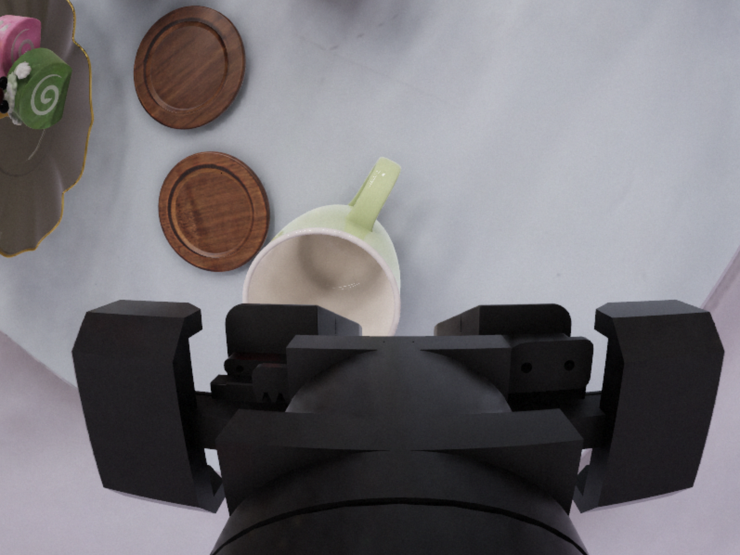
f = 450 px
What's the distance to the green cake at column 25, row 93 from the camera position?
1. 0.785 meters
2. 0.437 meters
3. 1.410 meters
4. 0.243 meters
4. 0.243 meters
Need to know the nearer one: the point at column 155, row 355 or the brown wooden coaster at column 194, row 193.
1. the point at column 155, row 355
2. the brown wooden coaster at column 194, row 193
1. the point at column 155, row 355
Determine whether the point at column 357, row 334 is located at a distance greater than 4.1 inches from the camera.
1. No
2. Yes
2. Yes
